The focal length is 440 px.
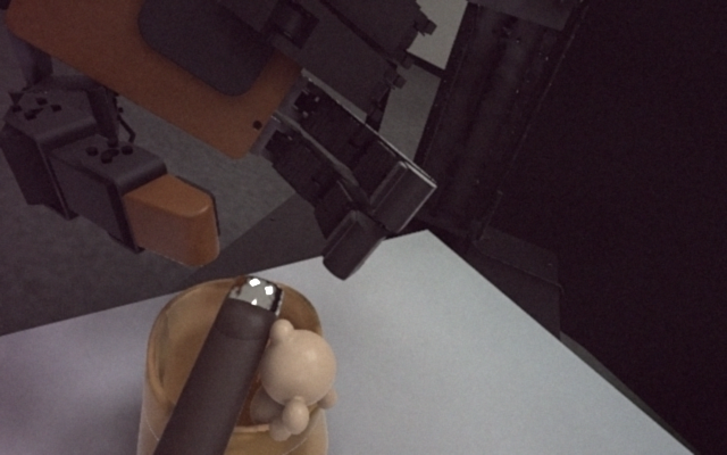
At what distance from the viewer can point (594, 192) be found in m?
1.120

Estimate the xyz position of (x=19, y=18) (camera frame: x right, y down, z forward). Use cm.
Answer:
(-14.9, -9.0, 19.0)

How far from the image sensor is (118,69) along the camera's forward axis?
21.1 centimetres

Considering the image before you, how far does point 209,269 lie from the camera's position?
0.635m

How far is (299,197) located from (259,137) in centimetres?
61.0

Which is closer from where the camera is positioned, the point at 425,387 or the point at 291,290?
the point at 291,290

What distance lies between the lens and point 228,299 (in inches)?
5.75

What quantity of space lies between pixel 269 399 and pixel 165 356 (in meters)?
0.052

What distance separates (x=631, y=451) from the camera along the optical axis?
0.877ft

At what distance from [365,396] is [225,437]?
134 millimetres

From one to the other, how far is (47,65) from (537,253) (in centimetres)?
88.1

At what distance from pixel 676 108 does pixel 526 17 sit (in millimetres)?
586

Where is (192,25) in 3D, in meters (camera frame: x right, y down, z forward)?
(-0.081, -0.096, 0.209)

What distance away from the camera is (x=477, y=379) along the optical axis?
28.4 centimetres

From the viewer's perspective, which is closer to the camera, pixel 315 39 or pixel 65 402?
pixel 315 39

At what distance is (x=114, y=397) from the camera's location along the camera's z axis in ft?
0.707

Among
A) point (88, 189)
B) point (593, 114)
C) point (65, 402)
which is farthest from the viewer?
point (593, 114)

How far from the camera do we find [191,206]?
0.152 metres

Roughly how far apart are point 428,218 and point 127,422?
25.87 inches

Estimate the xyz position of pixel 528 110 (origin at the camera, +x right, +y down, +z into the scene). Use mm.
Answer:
(444, -313, 1181)

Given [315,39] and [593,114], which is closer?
[315,39]

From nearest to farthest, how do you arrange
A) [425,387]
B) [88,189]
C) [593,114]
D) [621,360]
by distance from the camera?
[88,189]
[425,387]
[593,114]
[621,360]

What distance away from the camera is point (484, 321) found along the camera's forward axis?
0.333m
